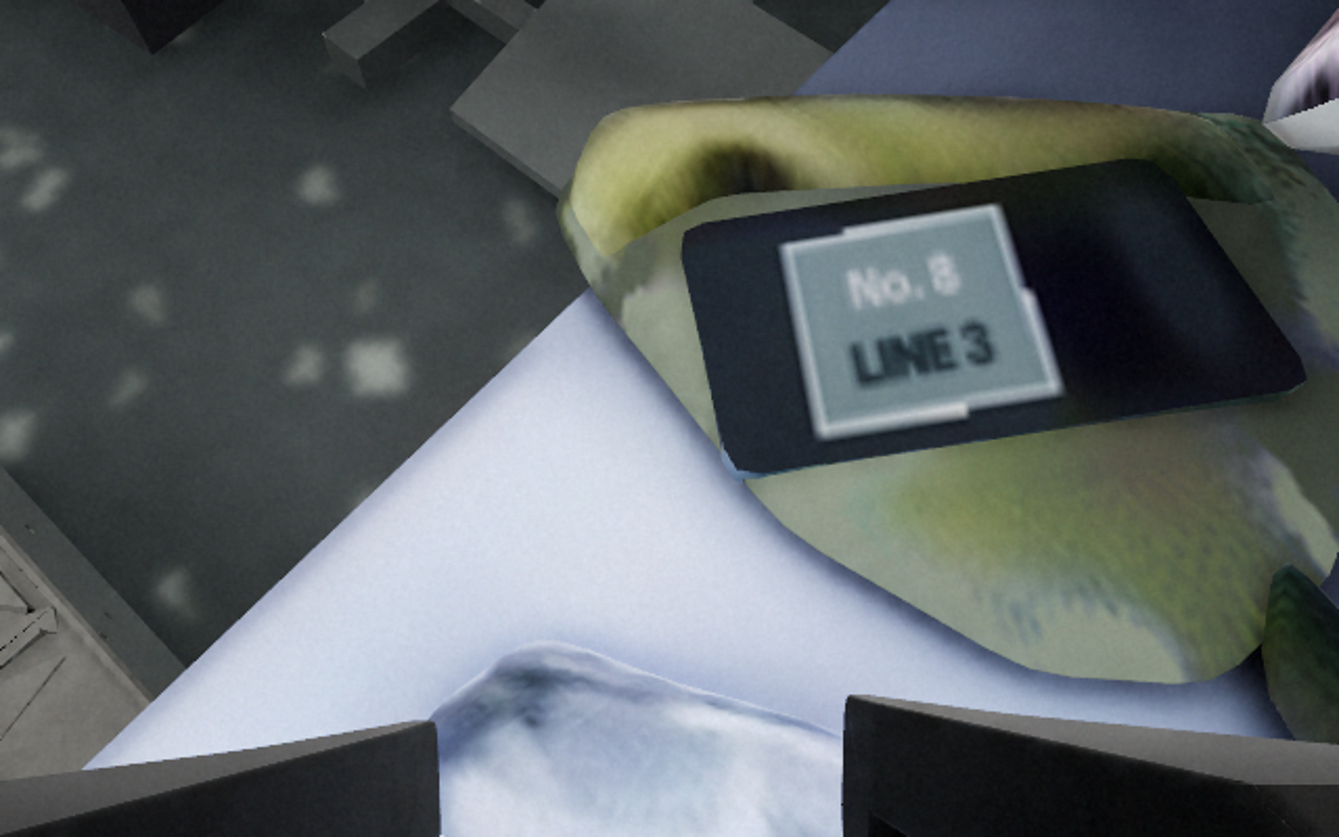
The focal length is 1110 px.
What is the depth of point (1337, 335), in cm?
30.0
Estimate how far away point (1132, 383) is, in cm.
28.9
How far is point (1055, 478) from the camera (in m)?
0.28
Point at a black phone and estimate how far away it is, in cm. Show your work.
Position in the image: (929, 354)
Edges: (703, 355), (1240, 273)
Size in the image = √((1240 - 703)² + (355 - 273)²) = 543 px
Real size ≈ 14.7 cm
Depth = focal length × real size / size in the image = 1110 × 14.7 / 543 = 30.0 cm
